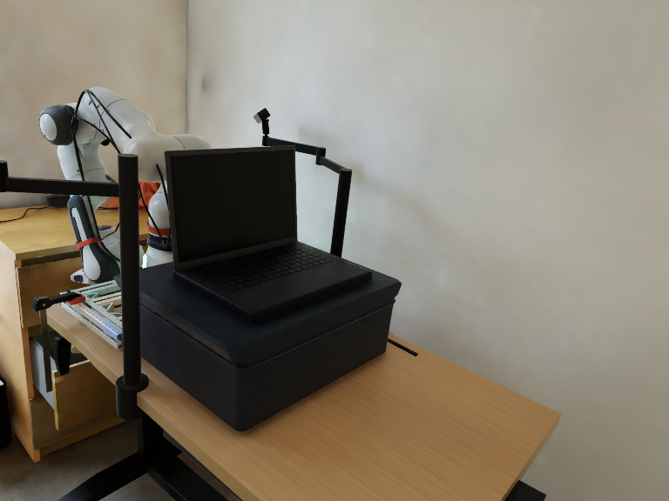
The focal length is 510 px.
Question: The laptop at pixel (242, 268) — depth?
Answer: 1.1 meters.

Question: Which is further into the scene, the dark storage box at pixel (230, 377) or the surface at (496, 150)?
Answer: The surface at (496, 150).

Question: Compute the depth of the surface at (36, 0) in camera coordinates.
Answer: 1.7 meters.

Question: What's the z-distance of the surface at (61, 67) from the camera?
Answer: 1.9 meters.

